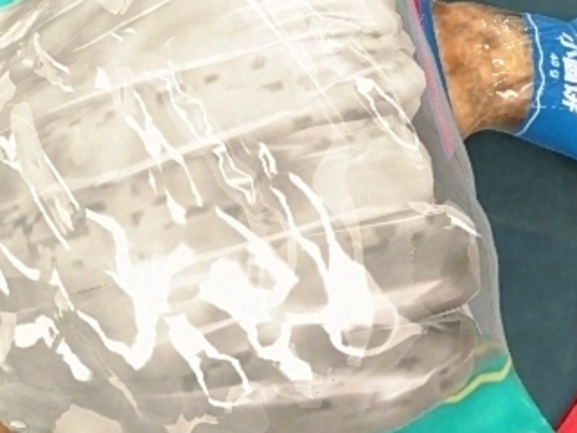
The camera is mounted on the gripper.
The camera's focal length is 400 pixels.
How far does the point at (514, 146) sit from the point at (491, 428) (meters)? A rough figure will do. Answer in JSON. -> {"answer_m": 0.21}
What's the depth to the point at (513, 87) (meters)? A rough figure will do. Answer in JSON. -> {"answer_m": 0.18}
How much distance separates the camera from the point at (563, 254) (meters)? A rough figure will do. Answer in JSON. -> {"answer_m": 0.23}
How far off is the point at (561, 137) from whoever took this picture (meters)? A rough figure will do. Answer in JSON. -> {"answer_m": 0.19}
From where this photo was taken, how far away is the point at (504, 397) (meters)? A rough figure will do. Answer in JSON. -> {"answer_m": 0.08}
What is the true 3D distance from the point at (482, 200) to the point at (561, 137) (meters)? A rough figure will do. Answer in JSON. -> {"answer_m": 0.07}
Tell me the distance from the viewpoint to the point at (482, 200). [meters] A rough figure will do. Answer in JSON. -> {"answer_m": 0.24}
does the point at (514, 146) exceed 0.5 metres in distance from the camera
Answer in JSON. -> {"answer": false}
